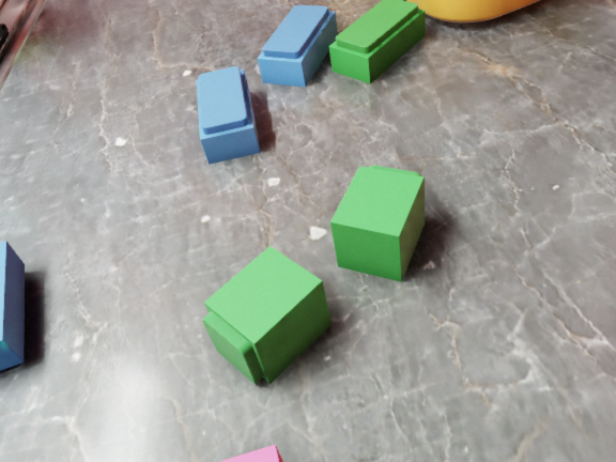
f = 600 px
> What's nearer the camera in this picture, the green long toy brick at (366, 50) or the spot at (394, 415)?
The closer one is the spot at (394, 415).
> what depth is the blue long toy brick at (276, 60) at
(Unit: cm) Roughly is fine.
I'd say 39 cm.
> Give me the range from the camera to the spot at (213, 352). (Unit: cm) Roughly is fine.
Its depth is about 27 cm.
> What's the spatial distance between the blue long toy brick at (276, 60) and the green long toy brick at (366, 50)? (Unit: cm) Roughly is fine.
roughly 6 cm
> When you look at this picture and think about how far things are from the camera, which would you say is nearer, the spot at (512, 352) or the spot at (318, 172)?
The spot at (512, 352) is closer.
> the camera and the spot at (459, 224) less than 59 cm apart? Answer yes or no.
Yes
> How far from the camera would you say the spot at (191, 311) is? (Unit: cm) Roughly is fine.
28 cm or so.
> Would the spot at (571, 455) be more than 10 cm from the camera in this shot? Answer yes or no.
Yes
